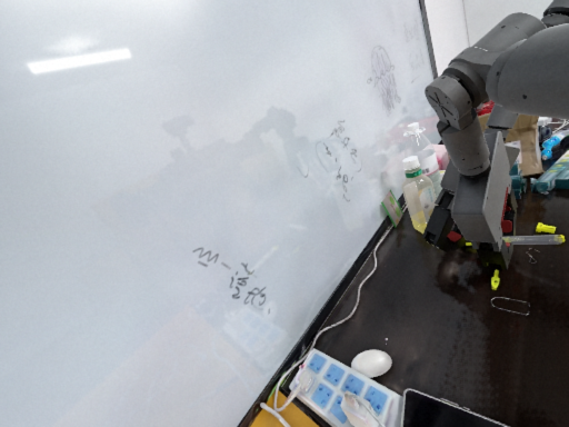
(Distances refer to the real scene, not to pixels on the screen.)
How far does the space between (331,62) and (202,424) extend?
2.886 ft

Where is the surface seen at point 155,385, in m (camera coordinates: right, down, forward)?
(-0.203, 0.269, 0.363)

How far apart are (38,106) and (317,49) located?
0.594m

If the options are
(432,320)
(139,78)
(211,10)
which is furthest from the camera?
(432,320)

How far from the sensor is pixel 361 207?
74.6cm

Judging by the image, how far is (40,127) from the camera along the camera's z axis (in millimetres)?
286

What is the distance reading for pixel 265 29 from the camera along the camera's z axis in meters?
0.506

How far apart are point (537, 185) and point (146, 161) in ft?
3.278

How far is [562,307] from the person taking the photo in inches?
16.48

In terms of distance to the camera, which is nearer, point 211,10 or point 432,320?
point 211,10

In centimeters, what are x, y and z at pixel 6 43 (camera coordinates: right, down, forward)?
(-32.2, -19.6, 26.9)

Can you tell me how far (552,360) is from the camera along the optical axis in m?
0.366

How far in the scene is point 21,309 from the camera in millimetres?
274

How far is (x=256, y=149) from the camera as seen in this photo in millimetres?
489

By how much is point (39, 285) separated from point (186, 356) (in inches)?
9.13

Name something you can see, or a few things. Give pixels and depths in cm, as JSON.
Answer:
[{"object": "white rounded case", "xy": [373, 364], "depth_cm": 44.2}, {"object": "flat green-bordered rectangle", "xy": [390, 204], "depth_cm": 83.0}]

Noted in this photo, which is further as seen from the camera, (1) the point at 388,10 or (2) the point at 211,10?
(1) the point at 388,10

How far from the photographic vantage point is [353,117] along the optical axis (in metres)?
0.723
